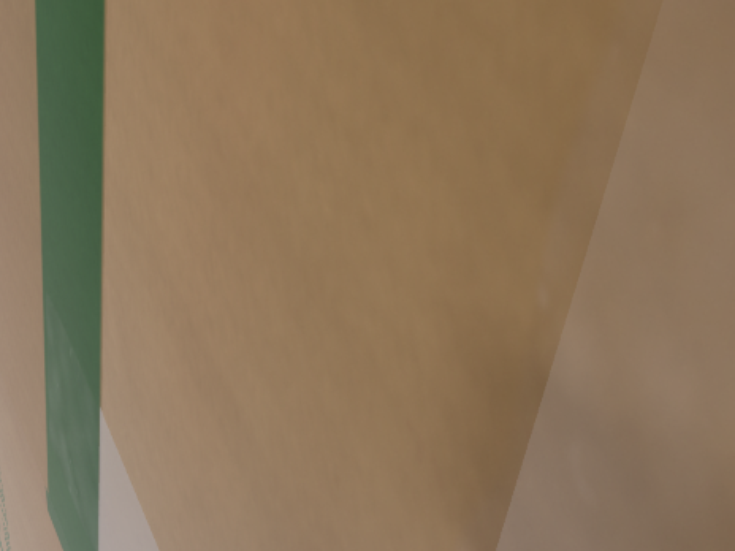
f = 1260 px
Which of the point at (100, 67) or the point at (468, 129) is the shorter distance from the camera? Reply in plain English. Of the point at (468, 129) and the point at (100, 67), the one nearer the lens is the point at (468, 129).
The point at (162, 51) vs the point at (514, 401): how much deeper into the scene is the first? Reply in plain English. The point at (162, 51) is farther from the camera than the point at (514, 401) by 7.0 cm.
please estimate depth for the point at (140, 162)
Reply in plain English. The distance from the camera to the point at (140, 162) is 18.8 cm.
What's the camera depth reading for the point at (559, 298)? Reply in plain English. The picture puts the point at (559, 298) at a depth of 9.2 cm.
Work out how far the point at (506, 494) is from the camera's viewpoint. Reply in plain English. In camera coordinates, the point at (506, 494) has a depth of 10.3 cm.
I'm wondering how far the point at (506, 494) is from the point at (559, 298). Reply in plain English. The straight-line distance between the point at (559, 298) and the point at (506, 494) is 2.0 cm.
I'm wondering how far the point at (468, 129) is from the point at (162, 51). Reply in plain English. The direct distance between the point at (162, 51) and the point at (468, 129) works out to 8.0 cm.
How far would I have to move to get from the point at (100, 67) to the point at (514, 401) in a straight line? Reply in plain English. The point at (100, 67) and the point at (514, 401) are 12.2 cm apart.
